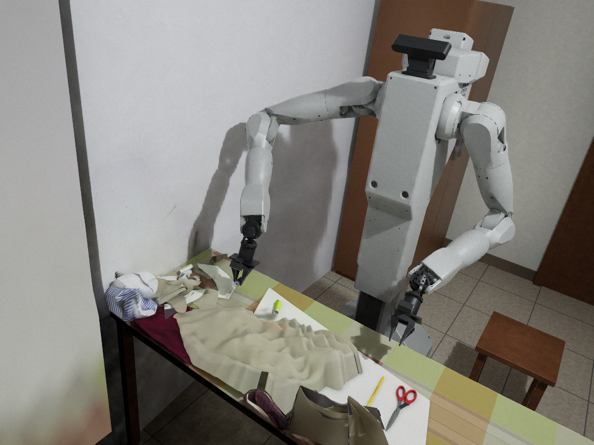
(1) Say how far the crumpled cloth at column 130, row 281 is from the surface at column 323, row 279. In metres, please.
Solution: 1.85 meters.
(2) Could you check which is nearer to the camera, the purple cloth at column 277, row 419 or the maroon cloth at column 171, row 336?
Solution: The purple cloth.
(3) In three-dimensional space, how far apart are the large beige fabric at column 271, row 345 and the surface at column 325, row 9 in metres?
Solution: 1.59 meters.
(4) How far apart, point to point, are the maroon cloth at column 171, row 336 and the purple cloth at column 277, row 419 in metres?
Solution: 0.47 meters.
(5) Please give distance of the blue striped cloth at column 128, row 311 from the brown sheet at column 329, row 423. In metres, please.
Solution: 0.77 meters.
